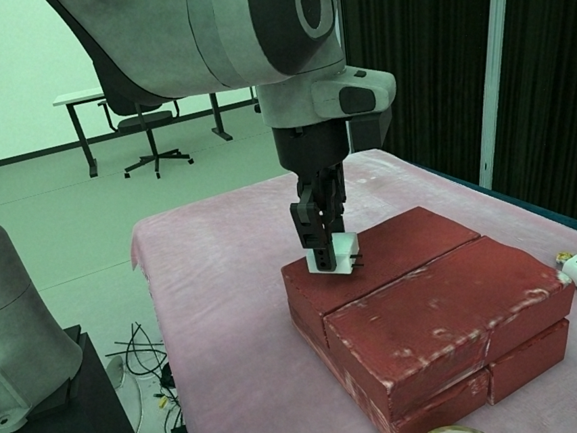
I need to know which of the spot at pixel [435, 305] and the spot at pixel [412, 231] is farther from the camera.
That would be the spot at pixel [412, 231].
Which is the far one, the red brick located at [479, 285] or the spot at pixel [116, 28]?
Farther: the red brick located at [479, 285]
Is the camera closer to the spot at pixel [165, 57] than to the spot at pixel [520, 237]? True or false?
true
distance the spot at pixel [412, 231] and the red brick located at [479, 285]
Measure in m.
Best guess: 0.134 meters.
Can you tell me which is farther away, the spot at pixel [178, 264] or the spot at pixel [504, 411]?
The farther one is the spot at pixel [178, 264].
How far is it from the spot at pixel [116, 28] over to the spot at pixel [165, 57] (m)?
Looks like 0.039 meters.
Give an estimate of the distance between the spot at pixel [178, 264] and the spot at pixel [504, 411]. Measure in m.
Somewhere around 0.590 meters.
